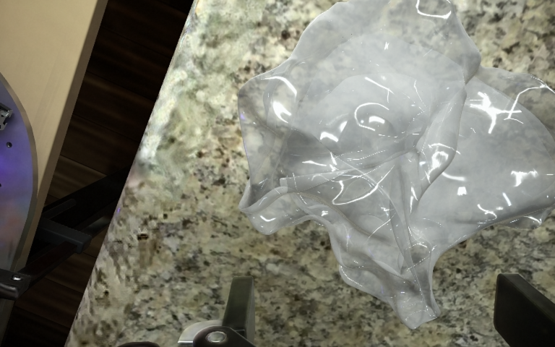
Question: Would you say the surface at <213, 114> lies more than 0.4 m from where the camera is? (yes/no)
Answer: no

